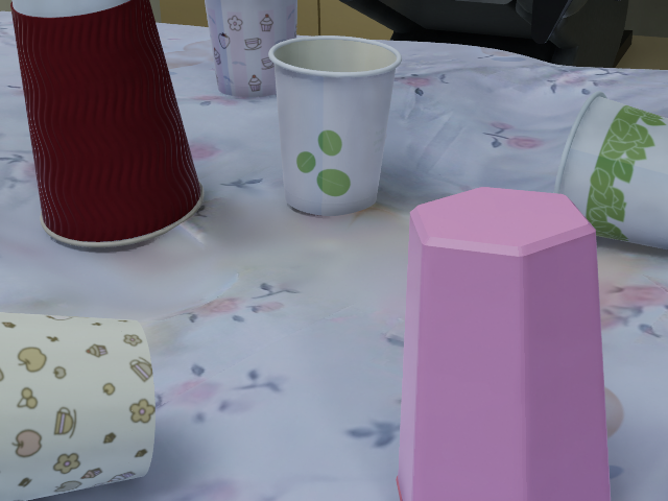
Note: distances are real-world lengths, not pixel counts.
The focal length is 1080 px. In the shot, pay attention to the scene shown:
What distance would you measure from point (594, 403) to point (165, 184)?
29.8 centimetres

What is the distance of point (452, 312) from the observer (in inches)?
11.84

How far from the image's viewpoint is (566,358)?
0.305 meters

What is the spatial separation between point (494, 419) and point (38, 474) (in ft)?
0.458

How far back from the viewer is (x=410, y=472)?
1.079 feet

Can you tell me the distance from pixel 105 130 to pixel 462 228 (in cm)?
27.2

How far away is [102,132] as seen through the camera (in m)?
0.527

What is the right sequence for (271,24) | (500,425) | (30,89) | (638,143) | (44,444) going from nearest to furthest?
(500,425)
(44,444)
(638,143)
(30,89)
(271,24)

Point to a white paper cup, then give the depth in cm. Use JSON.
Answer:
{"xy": [317, 90], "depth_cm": 53.8}

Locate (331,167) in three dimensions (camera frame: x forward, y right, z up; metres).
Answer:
(0.559, -0.001, 0.043)

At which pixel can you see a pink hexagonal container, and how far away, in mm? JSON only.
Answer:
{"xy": [526, 376], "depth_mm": 297}

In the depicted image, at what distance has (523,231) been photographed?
0.980 ft

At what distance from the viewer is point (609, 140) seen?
0.499 m

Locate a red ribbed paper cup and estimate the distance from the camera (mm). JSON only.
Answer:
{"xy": [130, 174], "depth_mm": 540}

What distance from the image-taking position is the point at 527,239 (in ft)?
0.960

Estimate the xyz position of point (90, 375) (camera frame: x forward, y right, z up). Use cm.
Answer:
(33.5, -7.5, -3.9)

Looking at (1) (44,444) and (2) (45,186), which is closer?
(1) (44,444)

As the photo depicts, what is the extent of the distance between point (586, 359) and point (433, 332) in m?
0.045

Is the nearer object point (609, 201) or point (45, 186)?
point (609, 201)

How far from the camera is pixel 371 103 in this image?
1.793 feet
